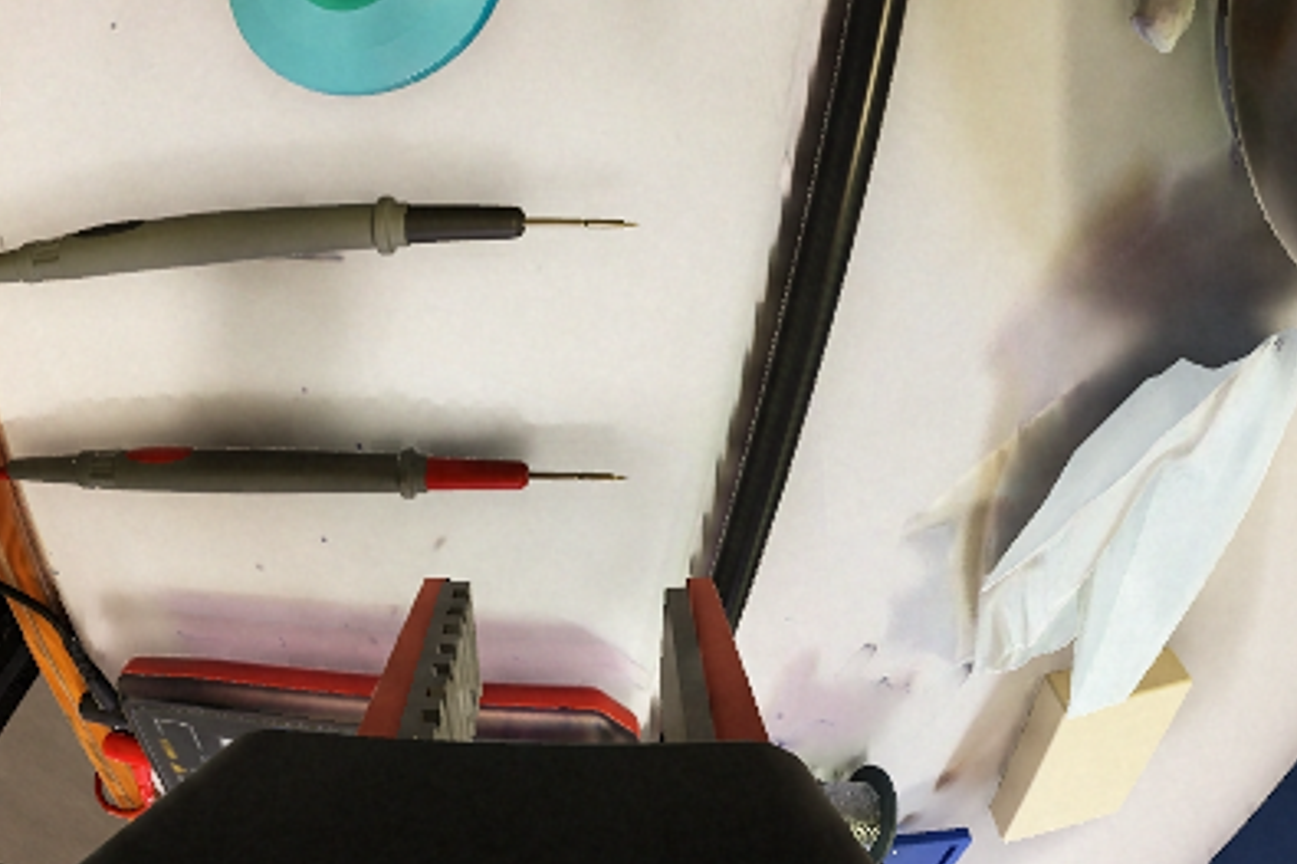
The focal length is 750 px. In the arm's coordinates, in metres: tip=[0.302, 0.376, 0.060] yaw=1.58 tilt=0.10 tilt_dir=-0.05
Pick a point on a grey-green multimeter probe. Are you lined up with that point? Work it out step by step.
Grey-green multimeter probe: pixel (198, 234)
Spot straight below the gripper: (575, 473)
Gap right in the image ≈ -0.068 m
Gap up in the image ≈ 0.052 m
Image right, in the arm's axes = (cos(yaw), sin(yaw)) = (cos(1.58), sin(1.58)) = (-0.009, 1.000)
Image up, in the arm's axes = (-sin(yaw), cos(yaw)) = (-1.000, -0.009)
Move = gap right * image right + gap up * image up = -0.068 * (-0.009, 1.000) + 0.052 * (-1.000, -0.009) = (-0.051, -0.068) m
Target = tip + move = (0.302, 0.376) + (-0.051, -0.068) = (0.251, 0.308) m
Length of the move = sqrt((-0.051)^2 + (-0.068)^2) = 0.085 m
Lined up (within 0.02 m)? 0.085 >= 0.02, so no
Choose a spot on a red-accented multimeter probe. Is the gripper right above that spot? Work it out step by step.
Red-accented multimeter probe: pixel (126, 471)
Spot straight below the gripper: (575, 473)
Gap right in the image ≈ -0.099 m
Gap up in the image ≈ 0.003 m
Image right, in the arm's axes = (cos(yaw), sin(yaw)) = (cos(1.58), sin(1.58)) = (-0.009, 1.000)
Image up, in the arm's axes = (-sin(yaw), cos(yaw)) = (-1.000, -0.009)
Move = gap right * image right + gap up * image up = -0.099 * (-0.009, 1.000) + 0.003 * (-1.000, -0.009) = (-0.002, -0.099) m
Target = tip + move = (0.302, 0.376) + (-0.002, -0.099) = (0.300, 0.277) m
Length of the move = sqrt((-0.002)^2 + (-0.099)^2) = 0.099 m
Lined up (within 0.02 m)? 0.099 >= 0.02, so no
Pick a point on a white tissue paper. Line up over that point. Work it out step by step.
White tissue paper: pixel (1147, 464)
Spot straight below the gripper: (575, 473)
Gap right in the image ≈ 0.116 m
Gap up in the image ≈ 0.015 m
Image right, in the arm's axes = (cos(yaw), sin(yaw)) = (cos(1.58), sin(1.58)) = (-0.009, 1.000)
Image up, in the arm's axes = (-sin(yaw), cos(yaw)) = (-1.000, -0.009)
Move = gap right * image right + gap up * image up = 0.116 * (-0.009, 1.000) + 0.015 * (-1.000, -0.009) = (-0.016, 0.116) m
Target = tip + move = (0.302, 0.376) + (-0.016, 0.116) = (0.286, 0.492) m
Length of the move = sqrt((-0.016)^2 + 0.116^2) = 0.117 m
Lined up already (within 0.02 m)? 0.117 >= 0.02, so no
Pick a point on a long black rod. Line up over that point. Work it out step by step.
Long black rod: pixel (865, 64)
Spot straight below the gripper: (575, 473)
Gap right in the image ≈ 0.046 m
Gap up in the image ≈ 0.080 m
Image right, in the arm's axes = (cos(yaw), sin(yaw)) = (cos(1.58), sin(1.58)) = (-0.009, 1.000)
Image up, in the arm's axes = (-sin(yaw), cos(yaw)) = (-1.000, -0.009)
Move = gap right * image right + gap up * image up = 0.046 * (-0.009, 1.000) + 0.080 * (-1.000, -0.009) = (-0.080, 0.045) m
Target = tip + move = (0.302, 0.376) + (-0.080, 0.045) = (0.222, 0.421) m
Length of the move = sqrt((-0.080)^2 + 0.045^2) = 0.092 m
Lined up already (within 0.02 m)? 0.092 >= 0.02, so no
